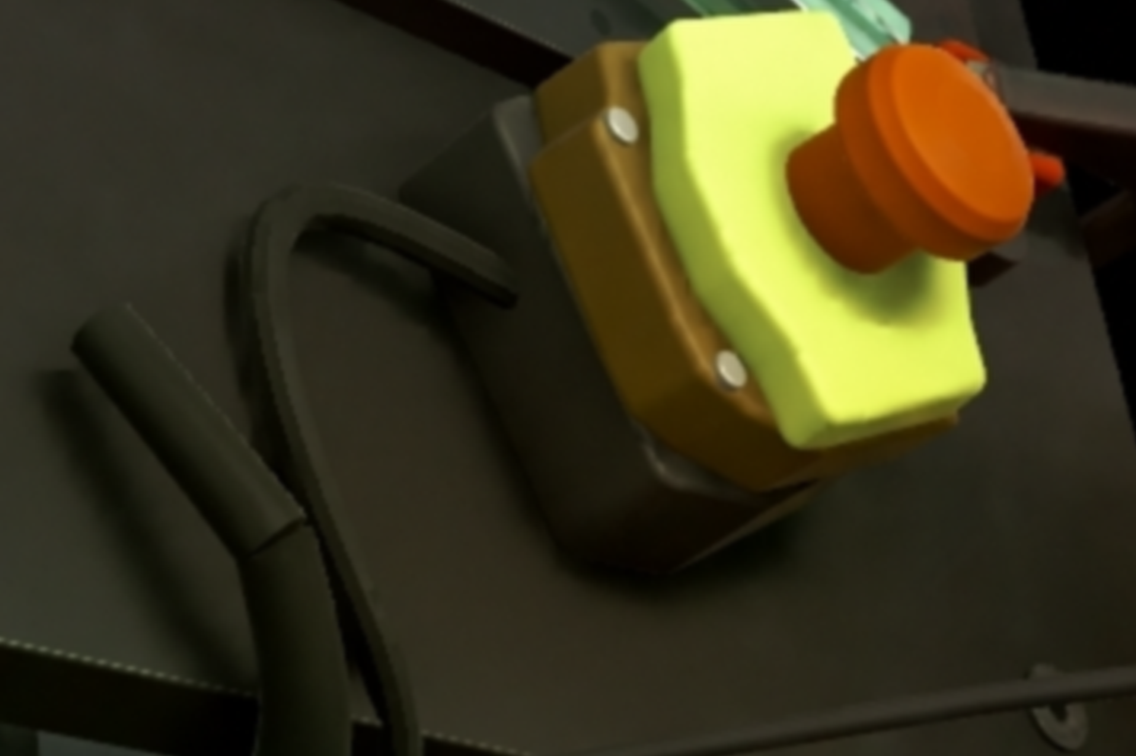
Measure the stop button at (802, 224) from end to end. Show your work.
Real size ≈ 10.5 cm
Edges: (482, 385), (1011, 121)
Size in pixels = √((1011 - 482)² + (385 - 121)²) = 591 px
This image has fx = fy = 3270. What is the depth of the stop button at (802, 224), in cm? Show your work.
Distance from the camera = focal length · real size / size in pixels = 3270 · 10.5 / 591 = 58.1 cm
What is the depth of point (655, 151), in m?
0.573
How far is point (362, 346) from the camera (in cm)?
57.8
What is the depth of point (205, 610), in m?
0.520
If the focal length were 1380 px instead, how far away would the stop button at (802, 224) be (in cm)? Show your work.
Distance from the camera = focal length · real size / size in pixels = 1380 · 10.5 / 591 = 24.5 cm
